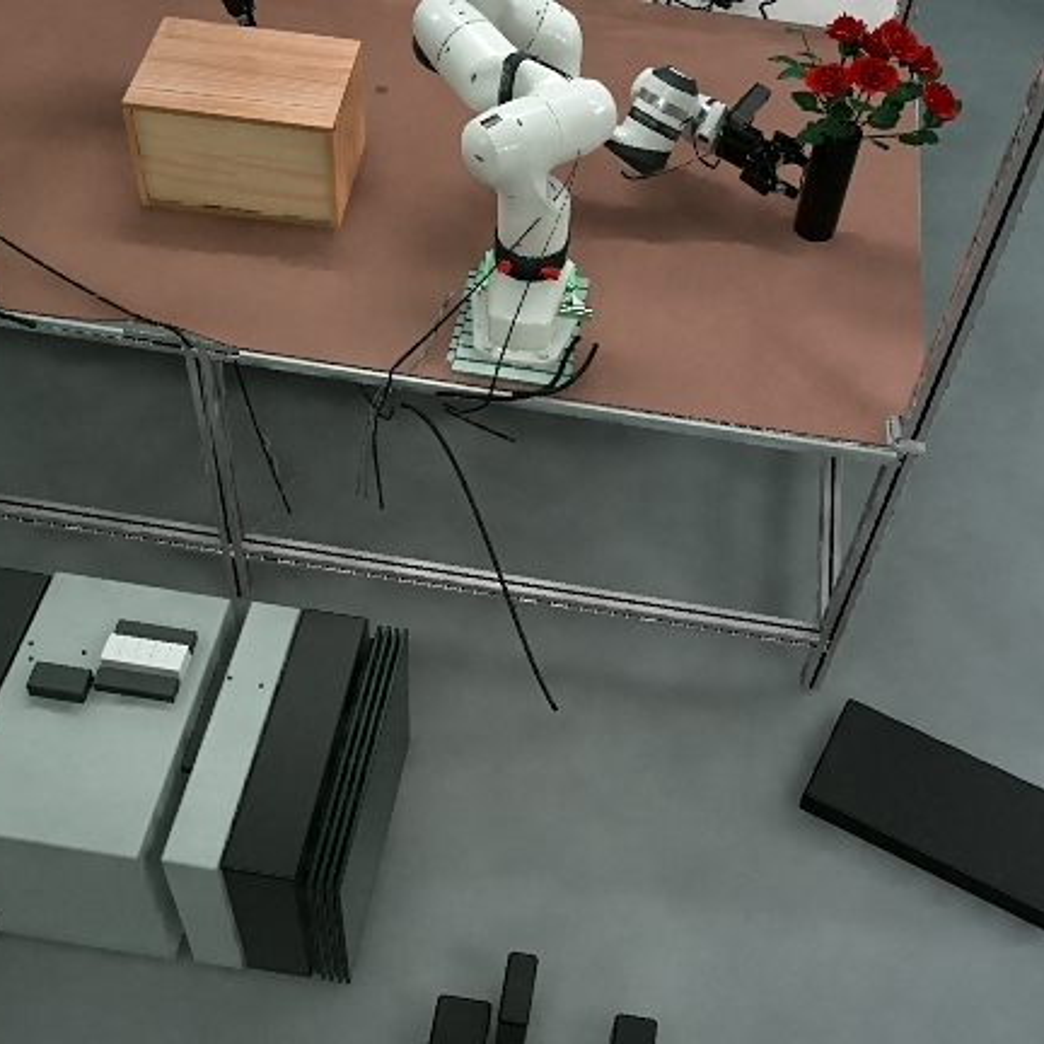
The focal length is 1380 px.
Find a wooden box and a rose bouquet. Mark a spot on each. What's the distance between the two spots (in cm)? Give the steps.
Wooden box: pixel (216, 122), depth ≈ 225.9 cm
Rose bouquet: pixel (873, 73), depth ≈ 219.5 cm
Gap in the image plane ≈ 106.3 cm
Depth gap = 225.9 - 219.5 = 6.4 cm
Total distance = √(gap in the image plane² + depth gap²) = √(106.3² + 6.4²) = 106.5 cm
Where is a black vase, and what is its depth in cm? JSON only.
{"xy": [810, 211], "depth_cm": 244.7}
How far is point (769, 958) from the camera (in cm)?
243.2
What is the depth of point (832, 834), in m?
2.594
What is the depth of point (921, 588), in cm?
298.2
